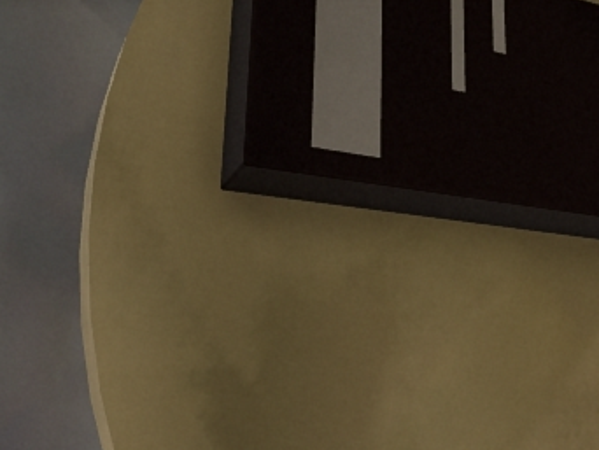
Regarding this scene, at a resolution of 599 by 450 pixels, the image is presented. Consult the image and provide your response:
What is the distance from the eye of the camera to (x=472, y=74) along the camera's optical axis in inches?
9.75

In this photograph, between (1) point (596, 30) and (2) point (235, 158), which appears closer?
(2) point (235, 158)

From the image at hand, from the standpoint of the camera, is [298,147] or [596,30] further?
[596,30]

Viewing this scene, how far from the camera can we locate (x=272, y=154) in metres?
0.222

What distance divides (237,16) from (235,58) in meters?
0.013

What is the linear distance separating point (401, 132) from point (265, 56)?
0.134ft

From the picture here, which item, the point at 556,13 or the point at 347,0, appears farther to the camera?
the point at 556,13

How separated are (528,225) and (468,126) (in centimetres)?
4.1

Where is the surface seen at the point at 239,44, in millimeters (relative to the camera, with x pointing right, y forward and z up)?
(-16, 239, 48)

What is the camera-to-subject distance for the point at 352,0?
0.240 metres

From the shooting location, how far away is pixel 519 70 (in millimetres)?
254

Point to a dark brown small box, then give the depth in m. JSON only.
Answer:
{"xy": [330, 32], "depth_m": 0.235}

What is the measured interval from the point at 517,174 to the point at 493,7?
5.2cm

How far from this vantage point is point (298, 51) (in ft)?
0.757

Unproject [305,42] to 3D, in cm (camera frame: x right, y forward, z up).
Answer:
(0.2, 23.2, 4.8)

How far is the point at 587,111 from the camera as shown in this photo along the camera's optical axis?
0.849 ft

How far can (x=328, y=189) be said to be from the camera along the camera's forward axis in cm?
23.6

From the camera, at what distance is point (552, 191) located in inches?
9.74
